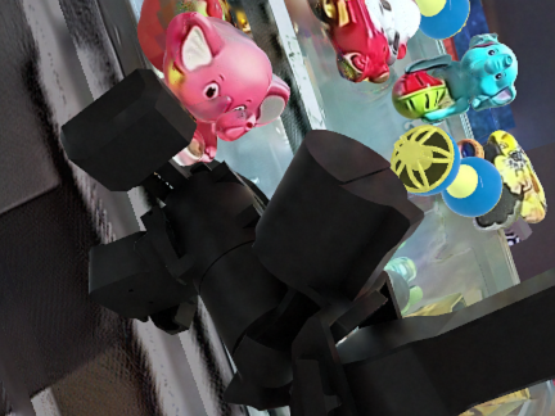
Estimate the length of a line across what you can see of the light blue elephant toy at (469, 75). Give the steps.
True span ≈ 12.0 cm
Edge pixels: (391, 98), (517, 62)
Span in pixels = sqrt((517 - 391)^2 + (98 - 62)^2) = 131 px
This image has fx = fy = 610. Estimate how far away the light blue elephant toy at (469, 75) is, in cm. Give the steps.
Depth = focal length * true span / span in pixels = 610 * 12.0 / 131 = 55.9 cm
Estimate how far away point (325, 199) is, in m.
0.27
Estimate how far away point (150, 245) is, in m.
0.35
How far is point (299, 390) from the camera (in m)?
0.29
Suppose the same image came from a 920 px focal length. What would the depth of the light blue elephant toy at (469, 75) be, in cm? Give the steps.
Depth = focal length * true span / span in pixels = 920 * 12.0 / 131 = 84.3 cm
